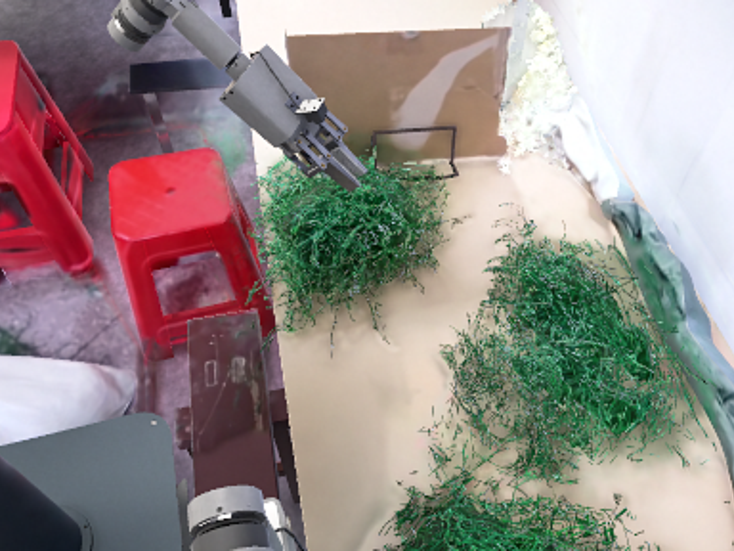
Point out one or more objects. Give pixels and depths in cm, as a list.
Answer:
- red plastic stool [2,98]: 189.9 cm

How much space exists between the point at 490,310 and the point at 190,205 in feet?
3.00

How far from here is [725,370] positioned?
96.9 cm

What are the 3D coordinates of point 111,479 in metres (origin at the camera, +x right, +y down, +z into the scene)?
(-0.547, 0.438, 1.514)

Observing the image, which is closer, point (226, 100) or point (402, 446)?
point (226, 100)

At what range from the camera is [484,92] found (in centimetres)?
119.9

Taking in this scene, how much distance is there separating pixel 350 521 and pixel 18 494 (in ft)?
2.02

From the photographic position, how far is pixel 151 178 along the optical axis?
1.79 metres

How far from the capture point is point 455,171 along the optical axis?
130.7 centimetres

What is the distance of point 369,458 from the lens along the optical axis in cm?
97.2

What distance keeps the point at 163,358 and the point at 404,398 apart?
1.16 m

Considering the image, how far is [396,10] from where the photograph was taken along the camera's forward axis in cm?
165.4

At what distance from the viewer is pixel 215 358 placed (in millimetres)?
1380

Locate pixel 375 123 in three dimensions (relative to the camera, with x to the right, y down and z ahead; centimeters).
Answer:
(1.6, -27.5, 123.9)

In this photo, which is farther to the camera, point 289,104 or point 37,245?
point 37,245

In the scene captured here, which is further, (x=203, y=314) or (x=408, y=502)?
(x=203, y=314)

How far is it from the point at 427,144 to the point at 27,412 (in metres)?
1.17

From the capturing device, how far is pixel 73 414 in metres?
1.76
